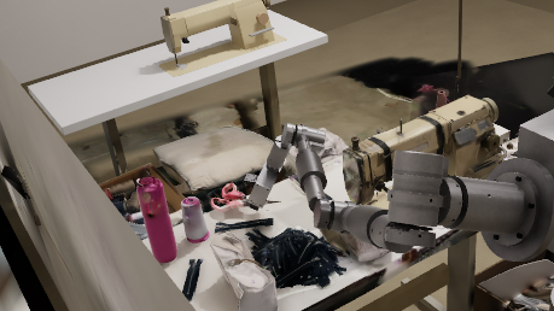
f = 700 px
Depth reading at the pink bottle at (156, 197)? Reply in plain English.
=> Maybe 169 cm.
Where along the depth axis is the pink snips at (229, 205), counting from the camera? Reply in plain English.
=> Roughly 194 cm from the viewpoint.
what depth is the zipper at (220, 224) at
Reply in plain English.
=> It's about 190 cm away.
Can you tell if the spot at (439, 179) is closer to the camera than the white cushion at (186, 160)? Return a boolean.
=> true
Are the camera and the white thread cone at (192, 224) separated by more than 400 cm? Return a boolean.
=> false
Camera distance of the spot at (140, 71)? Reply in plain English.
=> Looks like 293 cm.
